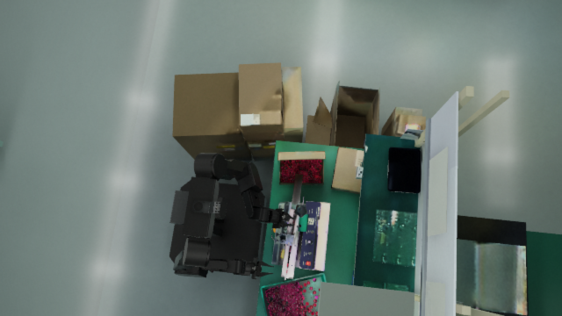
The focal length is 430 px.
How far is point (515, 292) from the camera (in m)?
2.10
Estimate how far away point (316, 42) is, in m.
3.61
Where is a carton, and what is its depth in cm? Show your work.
Position in the image: (257, 124)
Opposite edges: (259, 63), (261, 140)
Size in the image = √((261 - 259)² + (140 - 63)²) = 77 px
Actual size ≈ 50.1 cm
Distance = focal length · actual size / size in the image = 430 · 50.1 / 77 = 279.8 cm
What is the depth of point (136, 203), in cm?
332.5
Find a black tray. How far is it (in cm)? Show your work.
Position in the image: (406, 163)
Opposite edges: (403, 148), (403, 192)
Size in the image = 192 - 148 = 44 px
Actual size ≈ 23.0 cm
Distance = focal length · actual size / size in the image = 430 · 23.0 / 44 = 224.8 cm
